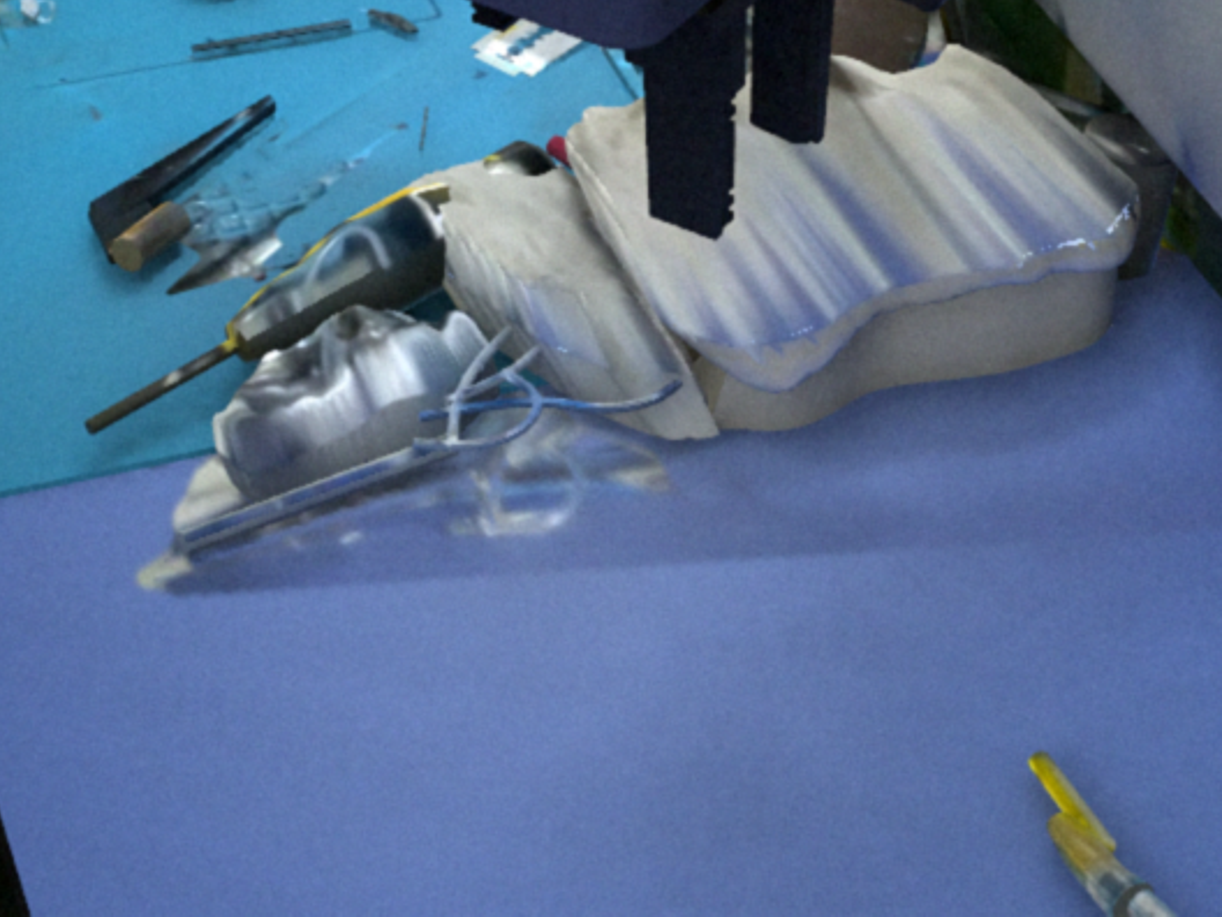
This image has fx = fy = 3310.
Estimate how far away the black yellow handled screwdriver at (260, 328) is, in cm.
75.6
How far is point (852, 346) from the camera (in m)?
0.748
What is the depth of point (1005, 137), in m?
0.763
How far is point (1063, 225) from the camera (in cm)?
75.7
